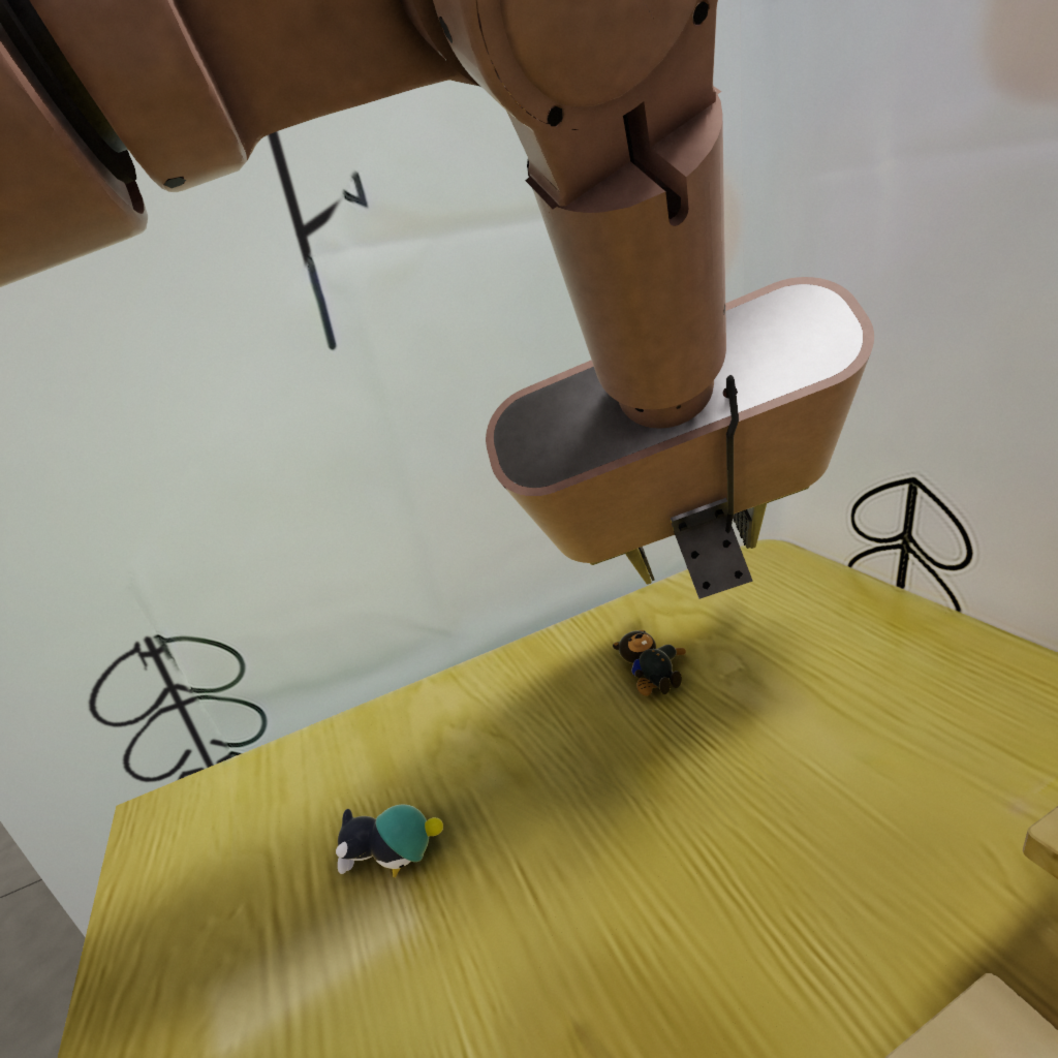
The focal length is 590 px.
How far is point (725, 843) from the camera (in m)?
0.28
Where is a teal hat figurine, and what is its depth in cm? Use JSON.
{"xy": [362, 840], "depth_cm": 29.0}
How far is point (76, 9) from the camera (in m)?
0.09
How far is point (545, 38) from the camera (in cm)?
10.6
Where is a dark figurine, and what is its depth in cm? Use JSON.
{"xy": [634, 652], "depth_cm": 40.1}
